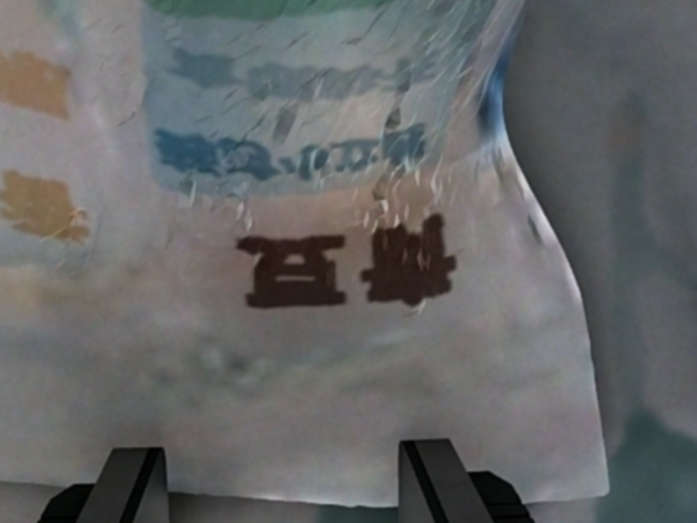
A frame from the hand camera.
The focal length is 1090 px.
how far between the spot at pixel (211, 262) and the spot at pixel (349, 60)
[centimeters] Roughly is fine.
3cm
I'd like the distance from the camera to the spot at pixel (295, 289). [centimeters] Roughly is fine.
14cm
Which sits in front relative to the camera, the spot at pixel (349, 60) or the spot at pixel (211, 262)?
the spot at pixel (349, 60)
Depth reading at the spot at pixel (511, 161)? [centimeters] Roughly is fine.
14cm
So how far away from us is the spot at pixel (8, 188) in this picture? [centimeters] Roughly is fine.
13cm
